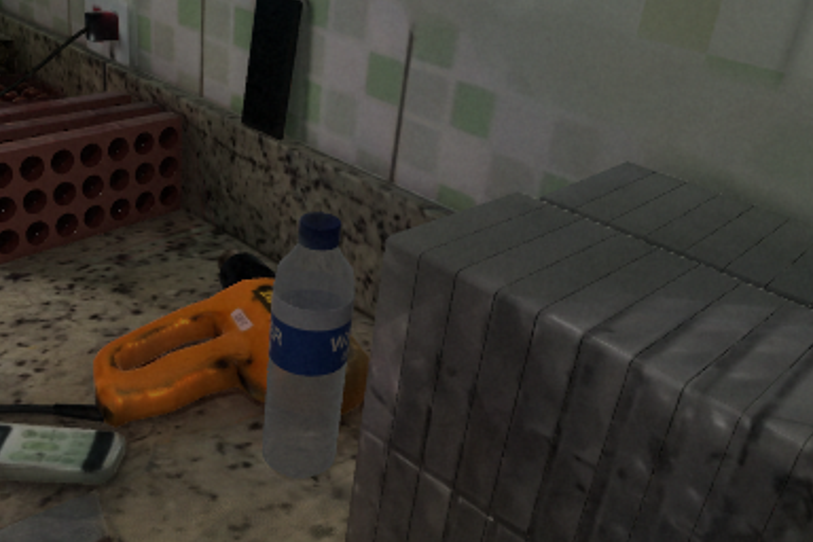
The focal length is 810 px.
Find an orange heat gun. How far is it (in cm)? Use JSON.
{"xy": [236, 331], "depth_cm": 77.2}
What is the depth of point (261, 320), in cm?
77.3
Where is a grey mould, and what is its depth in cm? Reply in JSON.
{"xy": [612, 504], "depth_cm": 39.7}
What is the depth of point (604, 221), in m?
0.51
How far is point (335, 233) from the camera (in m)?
0.58
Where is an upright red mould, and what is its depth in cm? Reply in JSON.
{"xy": [138, 168], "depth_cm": 105.4}
